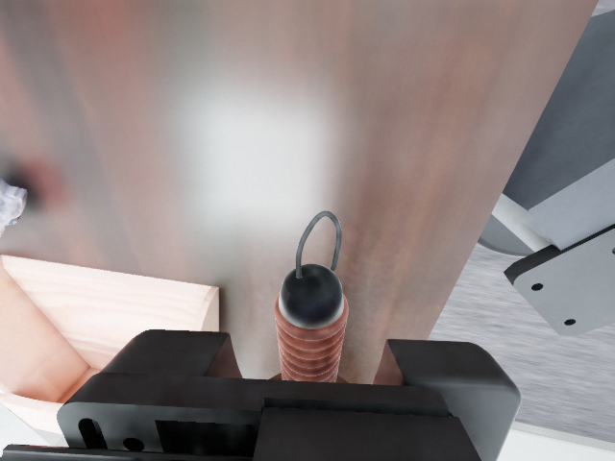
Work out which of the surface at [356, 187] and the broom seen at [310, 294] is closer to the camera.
That would be the broom seen at [310, 294].
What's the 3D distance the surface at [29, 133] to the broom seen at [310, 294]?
~0.201 m
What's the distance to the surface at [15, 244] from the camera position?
0.202 m.
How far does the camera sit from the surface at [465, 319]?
Roughly 1.104 m from the viewpoint.
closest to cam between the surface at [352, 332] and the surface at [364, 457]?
The surface at [364, 457] is the nearer one.
